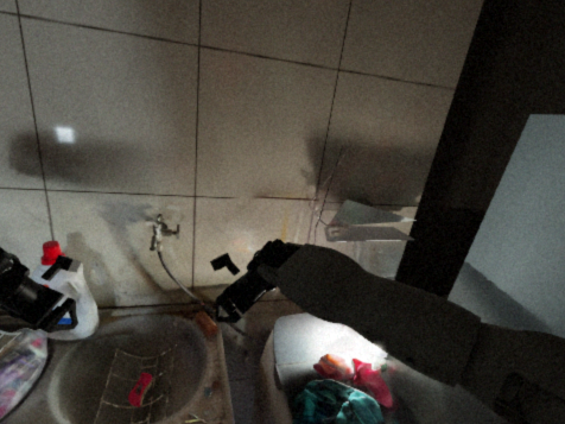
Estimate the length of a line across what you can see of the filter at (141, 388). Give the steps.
True size: about 21.6 cm
Edge pixels: (105, 383), (169, 392)
Size in pixels = sqrt((169 - 105)^2 + (392 - 383)^2) = 65 px
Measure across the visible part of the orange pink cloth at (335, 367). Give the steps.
True size: about 11.6 cm
Edge pixels: (317, 362), (355, 374)
Size in pixels = sqrt((355 - 317)^2 + (374 - 362)^2) = 40 px
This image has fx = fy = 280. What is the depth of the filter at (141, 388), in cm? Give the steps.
Depth = focal length * true size / size in pixels = 280 * 21.6 / 65 = 93.0 cm
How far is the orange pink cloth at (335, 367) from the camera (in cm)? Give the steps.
Depth = focal length * true size / size in pixels = 280 * 11.6 / 40 = 81.2 cm
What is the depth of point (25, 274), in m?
0.490
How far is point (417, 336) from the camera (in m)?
0.345
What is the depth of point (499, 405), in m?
0.320
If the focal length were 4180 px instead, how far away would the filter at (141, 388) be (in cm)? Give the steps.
Depth = focal length * true size / size in pixels = 4180 * 21.6 / 65 = 1389.0 cm
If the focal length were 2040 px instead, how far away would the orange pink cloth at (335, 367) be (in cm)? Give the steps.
Depth = focal length * true size / size in pixels = 2040 * 11.6 / 40 = 591.6 cm
